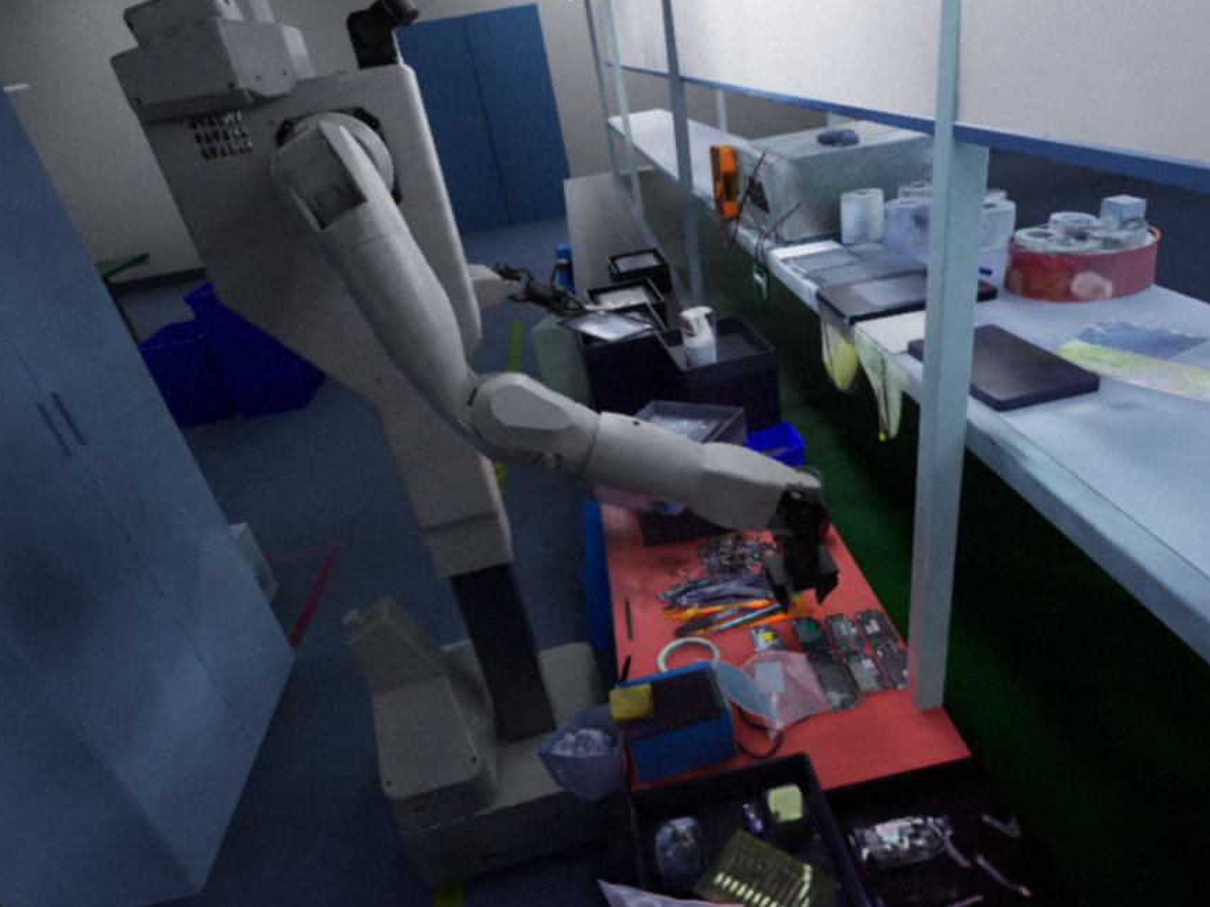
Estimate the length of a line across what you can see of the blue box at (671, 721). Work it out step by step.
Actual size ≈ 14.4 cm
Endpoints: (624, 735), (730, 706)
Size in pixels = sqrt((730 - 624)^2 + (735 - 706)^2) = 110 px
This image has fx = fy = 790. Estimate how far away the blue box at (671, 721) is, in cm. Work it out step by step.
Distance from the camera = focal length * actual size / size in pixels = 790 * 14.4 / 110 = 103.4 cm
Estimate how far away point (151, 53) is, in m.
1.063
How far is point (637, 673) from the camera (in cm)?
127.8
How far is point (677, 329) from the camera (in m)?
1.992
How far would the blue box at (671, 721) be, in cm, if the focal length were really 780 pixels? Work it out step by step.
Distance from the camera = focal length * actual size / size in pixels = 780 * 14.4 / 110 = 102.1 cm
